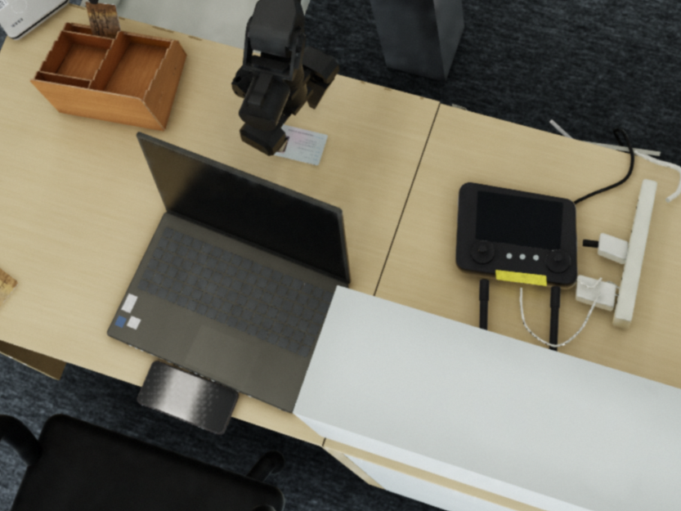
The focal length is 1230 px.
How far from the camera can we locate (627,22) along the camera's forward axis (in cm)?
273.4

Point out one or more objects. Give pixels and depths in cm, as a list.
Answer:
- grey laptop [248, 296]: 191.6 cm
- brown box [87, 74]: 201.8 cm
- white power strip [627, 291]: 179.4 cm
- black remote controller [516, 239]: 185.5 cm
- phone [216, 402]: 188.6 cm
- flat white box [8, 6]: 211.6 cm

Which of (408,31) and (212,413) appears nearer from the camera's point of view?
(212,413)

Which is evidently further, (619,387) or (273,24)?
(273,24)

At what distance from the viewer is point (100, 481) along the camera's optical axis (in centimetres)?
213.3

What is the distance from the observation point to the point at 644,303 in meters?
1.842

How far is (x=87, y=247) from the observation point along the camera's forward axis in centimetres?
199.6

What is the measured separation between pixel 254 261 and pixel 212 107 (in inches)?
11.13

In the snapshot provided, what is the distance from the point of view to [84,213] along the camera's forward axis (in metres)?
2.013

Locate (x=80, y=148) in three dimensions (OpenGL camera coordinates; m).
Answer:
(-0.431, 0.177, -2.046)

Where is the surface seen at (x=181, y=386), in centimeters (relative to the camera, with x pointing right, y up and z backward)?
(-24.5, -20.2, -190.0)

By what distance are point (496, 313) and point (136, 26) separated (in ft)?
2.577

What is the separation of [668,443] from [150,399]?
0.791m

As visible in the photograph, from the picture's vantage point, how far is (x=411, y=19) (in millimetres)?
2500

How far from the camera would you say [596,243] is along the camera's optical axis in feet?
6.056

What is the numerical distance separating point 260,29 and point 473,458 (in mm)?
649

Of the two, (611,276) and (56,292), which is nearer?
(611,276)

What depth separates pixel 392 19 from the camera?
2.531m
